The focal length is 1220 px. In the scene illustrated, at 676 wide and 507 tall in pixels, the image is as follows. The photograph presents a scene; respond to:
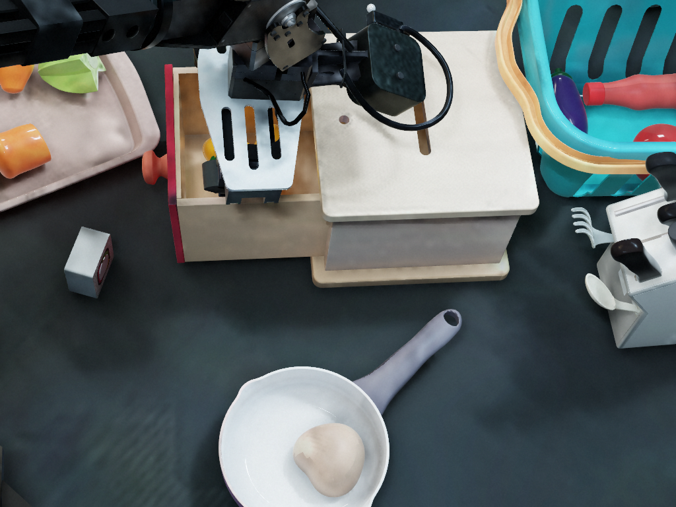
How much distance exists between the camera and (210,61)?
2.535 ft

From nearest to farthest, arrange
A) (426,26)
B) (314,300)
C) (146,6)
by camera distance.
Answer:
(146,6)
(314,300)
(426,26)

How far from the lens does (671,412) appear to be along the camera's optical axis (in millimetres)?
883

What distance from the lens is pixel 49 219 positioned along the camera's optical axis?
90.7cm

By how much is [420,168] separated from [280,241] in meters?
0.12

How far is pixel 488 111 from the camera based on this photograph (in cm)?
85.4

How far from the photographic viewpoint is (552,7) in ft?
3.06

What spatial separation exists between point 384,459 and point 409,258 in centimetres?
15.4

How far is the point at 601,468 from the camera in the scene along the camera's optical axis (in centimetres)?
85.9

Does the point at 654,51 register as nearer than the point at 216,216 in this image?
No

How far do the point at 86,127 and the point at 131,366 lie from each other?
201mm

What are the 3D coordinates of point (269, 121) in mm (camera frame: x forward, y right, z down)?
(781, -44, -85)

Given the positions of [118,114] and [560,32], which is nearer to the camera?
[118,114]

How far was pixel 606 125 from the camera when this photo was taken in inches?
38.90

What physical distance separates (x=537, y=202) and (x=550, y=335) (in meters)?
0.12

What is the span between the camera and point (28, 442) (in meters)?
0.83

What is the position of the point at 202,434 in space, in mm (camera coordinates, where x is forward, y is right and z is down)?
(844, -94, 125)
